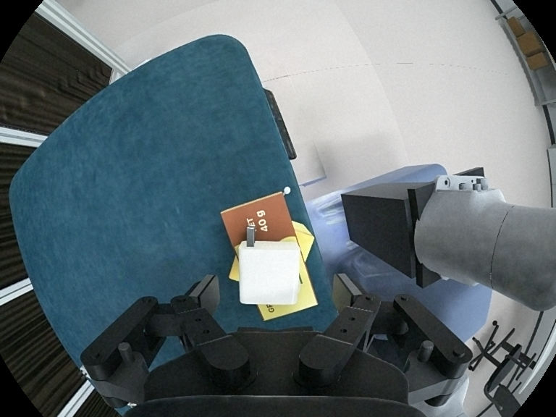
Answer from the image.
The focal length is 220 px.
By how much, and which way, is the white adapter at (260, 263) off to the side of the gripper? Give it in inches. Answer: left 0.5 in
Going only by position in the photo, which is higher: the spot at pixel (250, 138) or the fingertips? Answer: the spot at pixel (250, 138)
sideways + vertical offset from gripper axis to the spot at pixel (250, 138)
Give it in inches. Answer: left 1.3 in, up 5.4 in
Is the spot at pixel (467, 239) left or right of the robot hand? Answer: right
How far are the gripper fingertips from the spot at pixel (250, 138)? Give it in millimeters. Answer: 198 mm
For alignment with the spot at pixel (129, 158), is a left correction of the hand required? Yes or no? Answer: yes
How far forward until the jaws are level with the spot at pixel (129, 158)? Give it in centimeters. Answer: 12.9 cm
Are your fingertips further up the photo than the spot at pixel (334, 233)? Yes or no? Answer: no
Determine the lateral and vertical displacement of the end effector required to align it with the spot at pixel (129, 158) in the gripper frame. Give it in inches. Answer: left 8.7 in, up 4.8 in
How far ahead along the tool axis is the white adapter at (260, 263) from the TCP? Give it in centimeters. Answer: 2.3 cm
